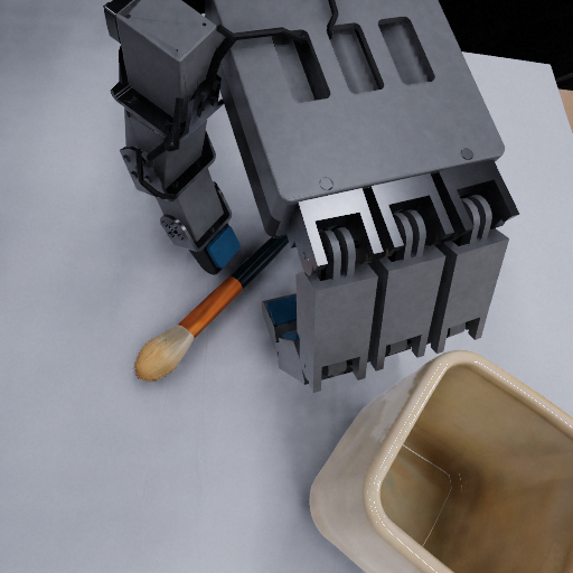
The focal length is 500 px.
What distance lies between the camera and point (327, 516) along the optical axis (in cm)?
22.3

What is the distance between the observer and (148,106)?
22.2 centimetres

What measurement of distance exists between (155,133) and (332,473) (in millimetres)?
173

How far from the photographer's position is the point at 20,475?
0.836ft

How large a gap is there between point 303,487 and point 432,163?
183mm

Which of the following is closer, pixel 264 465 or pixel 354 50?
pixel 354 50

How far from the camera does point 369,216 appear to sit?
0.189 m

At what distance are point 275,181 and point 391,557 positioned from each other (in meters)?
0.144

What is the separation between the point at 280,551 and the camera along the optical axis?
259 millimetres

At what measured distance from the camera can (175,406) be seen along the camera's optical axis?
0.282m

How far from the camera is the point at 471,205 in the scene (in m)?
0.203

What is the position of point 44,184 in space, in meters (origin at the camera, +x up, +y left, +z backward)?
(0.068, 0.160, -0.328)

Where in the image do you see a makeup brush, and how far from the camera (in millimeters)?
[158,357], 272 millimeters

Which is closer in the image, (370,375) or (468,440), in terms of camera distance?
(468,440)

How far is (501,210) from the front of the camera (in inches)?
8.06

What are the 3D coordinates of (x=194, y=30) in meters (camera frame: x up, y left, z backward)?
(0.096, 0.035, -0.186)

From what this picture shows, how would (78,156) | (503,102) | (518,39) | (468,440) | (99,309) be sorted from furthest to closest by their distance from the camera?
1. (518,39)
2. (503,102)
3. (78,156)
4. (99,309)
5. (468,440)

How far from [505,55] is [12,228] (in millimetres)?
1230
